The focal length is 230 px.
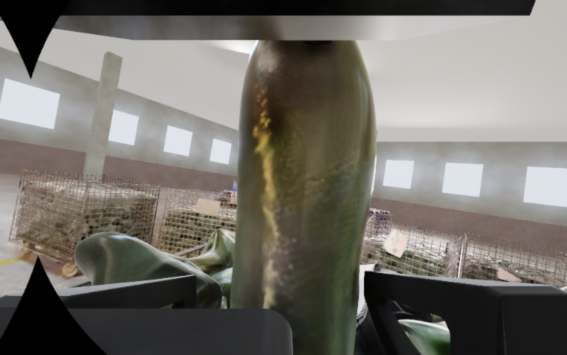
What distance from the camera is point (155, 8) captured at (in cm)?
1.7

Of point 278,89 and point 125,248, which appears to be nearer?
point 278,89

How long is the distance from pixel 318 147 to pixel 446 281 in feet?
0.237

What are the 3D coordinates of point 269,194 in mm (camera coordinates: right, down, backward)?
(-7, 8, -112)

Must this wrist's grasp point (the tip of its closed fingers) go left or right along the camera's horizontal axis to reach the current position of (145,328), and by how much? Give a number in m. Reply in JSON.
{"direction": "left", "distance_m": 0.025}

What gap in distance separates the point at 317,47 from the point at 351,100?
0.109ft

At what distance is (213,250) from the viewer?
63.3cm

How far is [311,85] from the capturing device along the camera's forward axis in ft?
0.402

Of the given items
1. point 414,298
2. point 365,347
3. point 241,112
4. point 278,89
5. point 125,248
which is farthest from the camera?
point 125,248

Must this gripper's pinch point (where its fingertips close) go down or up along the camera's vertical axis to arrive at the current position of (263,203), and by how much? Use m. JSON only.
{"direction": "up", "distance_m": 0.045}

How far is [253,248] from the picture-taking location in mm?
107

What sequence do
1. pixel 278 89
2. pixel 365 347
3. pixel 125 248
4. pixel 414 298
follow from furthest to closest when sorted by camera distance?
pixel 125 248
pixel 365 347
pixel 278 89
pixel 414 298

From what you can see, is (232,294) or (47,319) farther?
(232,294)

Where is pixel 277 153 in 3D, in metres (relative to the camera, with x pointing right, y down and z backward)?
(-0.003, -0.012, -0.119)

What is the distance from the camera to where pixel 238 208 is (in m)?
0.142

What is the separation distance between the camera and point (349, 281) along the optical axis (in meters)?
0.099

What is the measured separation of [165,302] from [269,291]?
0.043 meters

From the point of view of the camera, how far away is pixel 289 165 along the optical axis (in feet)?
0.375

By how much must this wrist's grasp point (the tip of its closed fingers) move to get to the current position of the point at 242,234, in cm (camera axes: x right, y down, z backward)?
(-2.0, -2.7, 0.0)

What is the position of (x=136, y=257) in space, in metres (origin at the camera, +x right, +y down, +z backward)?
(-0.223, 0.121, -0.356)

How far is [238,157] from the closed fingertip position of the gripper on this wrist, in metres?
0.080

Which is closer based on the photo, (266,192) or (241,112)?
(266,192)

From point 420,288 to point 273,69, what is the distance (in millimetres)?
120

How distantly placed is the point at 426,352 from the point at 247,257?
42.9 centimetres

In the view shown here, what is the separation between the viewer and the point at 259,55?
0.135m

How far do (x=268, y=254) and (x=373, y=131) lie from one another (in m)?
0.089

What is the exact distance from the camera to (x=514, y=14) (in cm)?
1.7
